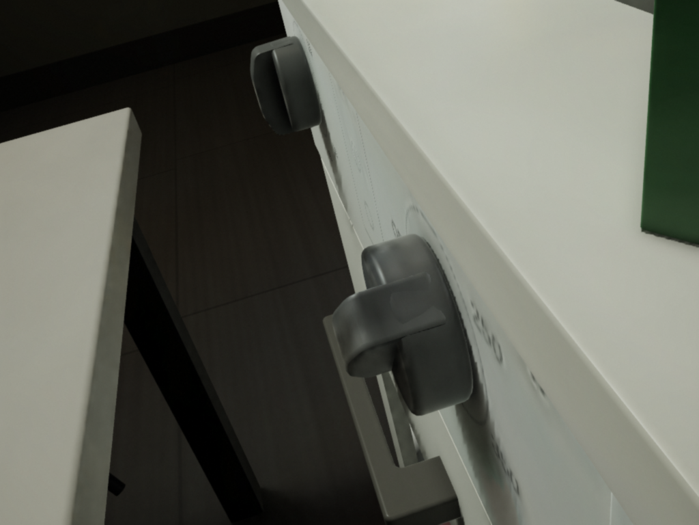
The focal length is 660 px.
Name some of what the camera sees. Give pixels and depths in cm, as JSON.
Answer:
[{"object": "oven knob", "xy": [394, 319], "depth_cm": 13.3}]

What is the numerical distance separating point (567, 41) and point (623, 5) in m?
0.016

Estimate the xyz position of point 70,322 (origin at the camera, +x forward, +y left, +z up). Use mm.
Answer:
(285, 121, -26)

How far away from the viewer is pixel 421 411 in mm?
143

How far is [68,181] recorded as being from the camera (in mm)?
412

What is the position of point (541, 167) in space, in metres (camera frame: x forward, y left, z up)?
(0.070, -0.020, 0.010)

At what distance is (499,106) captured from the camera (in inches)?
3.29

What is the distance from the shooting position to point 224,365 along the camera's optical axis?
0.899 metres

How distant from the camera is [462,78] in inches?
3.68

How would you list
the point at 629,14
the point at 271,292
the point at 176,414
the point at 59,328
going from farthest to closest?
the point at 271,292 > the point at 176,414 > the point at 59,328 > the point at 629,14

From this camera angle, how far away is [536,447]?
10.8 centimetres

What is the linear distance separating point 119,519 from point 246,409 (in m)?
0.188

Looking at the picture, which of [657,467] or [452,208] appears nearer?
[657,467]

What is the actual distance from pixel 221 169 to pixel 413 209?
1.305 metres

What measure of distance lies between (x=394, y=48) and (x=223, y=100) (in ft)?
5.666

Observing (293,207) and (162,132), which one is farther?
(162,132)

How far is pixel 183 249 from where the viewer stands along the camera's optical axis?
117.2cm

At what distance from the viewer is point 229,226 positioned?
1203 mm
